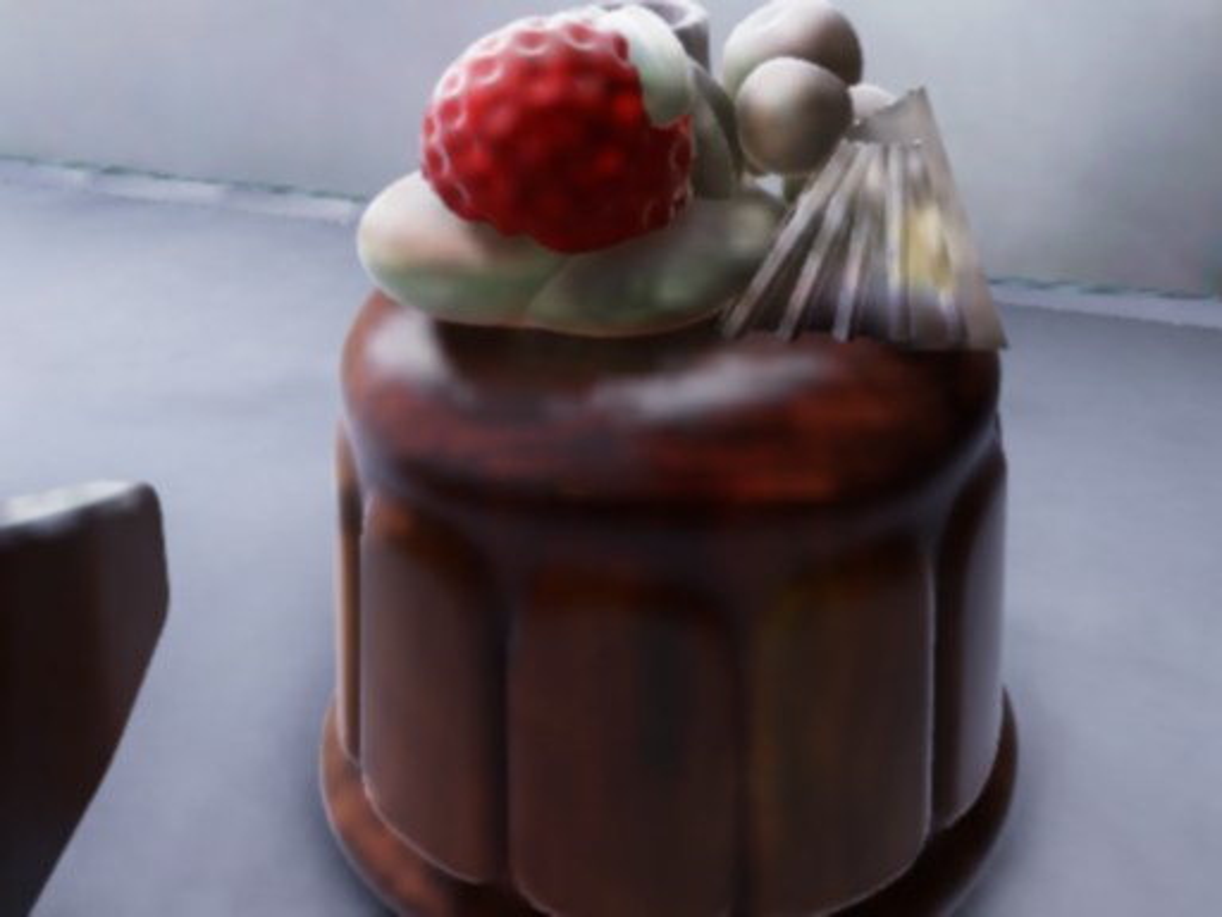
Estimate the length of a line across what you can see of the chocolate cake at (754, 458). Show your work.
Physical size ≈ 5.0 cm
Edges: (332, 458), (1006, 458)
Size in pixels = 1006 - 332 = 674 px
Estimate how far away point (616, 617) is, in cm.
8.6
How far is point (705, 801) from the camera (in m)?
0.092
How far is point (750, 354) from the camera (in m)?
0.089
